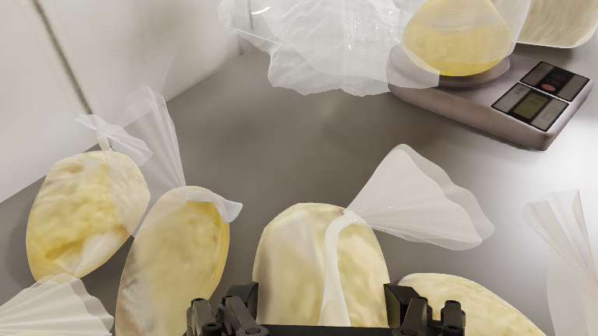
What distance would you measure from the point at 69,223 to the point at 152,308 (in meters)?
0.10

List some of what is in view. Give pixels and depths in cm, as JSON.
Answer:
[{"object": "filled yellow bag", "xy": [335, 274], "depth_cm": 17.8}, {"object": "kitchen scale", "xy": [488, 99], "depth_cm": 38.9}]

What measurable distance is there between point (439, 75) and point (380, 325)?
1.083ft

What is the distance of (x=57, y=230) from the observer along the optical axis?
24.7cm

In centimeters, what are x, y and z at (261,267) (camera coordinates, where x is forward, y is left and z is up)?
(21.0, 2.2, -5.9)

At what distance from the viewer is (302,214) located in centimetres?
22.5

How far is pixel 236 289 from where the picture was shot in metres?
0.19

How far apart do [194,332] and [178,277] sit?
0.07 meters

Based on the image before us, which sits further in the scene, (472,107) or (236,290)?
(472,107)

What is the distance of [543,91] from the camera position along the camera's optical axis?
0.41m

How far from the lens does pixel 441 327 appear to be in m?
0.15

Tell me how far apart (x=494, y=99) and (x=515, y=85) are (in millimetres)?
45

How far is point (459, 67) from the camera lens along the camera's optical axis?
15.63 inches

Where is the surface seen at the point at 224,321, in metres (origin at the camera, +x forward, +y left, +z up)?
(0.153, 0.032, -0.066)

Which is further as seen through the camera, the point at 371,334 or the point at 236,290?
the point at 236,290

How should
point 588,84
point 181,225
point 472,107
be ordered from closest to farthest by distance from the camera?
point 181,225 → point 472,107 → point 588,84

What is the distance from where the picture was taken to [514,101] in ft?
1.27

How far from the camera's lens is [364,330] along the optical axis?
0.440ft
